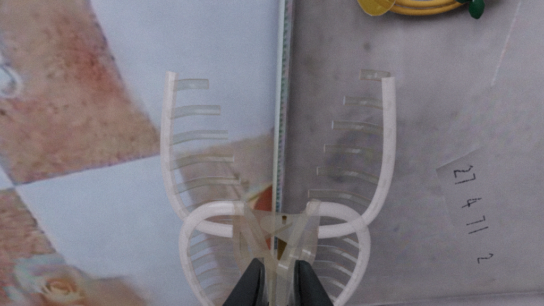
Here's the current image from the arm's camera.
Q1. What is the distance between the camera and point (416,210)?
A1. Looks like 14.9 centimetres.

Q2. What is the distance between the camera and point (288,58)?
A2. Looks like 8.7 centimetres.

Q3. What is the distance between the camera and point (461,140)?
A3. Looks like 13.5 centimetres.

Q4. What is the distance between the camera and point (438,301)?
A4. Looks like 18.0 centimetres.

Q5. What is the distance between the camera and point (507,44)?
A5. Looks like 11.8 centimetres.

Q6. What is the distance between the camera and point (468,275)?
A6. Looks like 17.4 centimetres.

